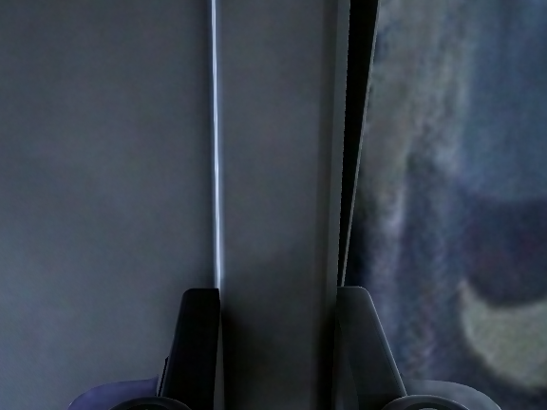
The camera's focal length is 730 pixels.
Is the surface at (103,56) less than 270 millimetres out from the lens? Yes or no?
yes

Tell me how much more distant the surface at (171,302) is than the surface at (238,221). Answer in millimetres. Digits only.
26

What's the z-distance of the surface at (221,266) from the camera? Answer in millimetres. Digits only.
108

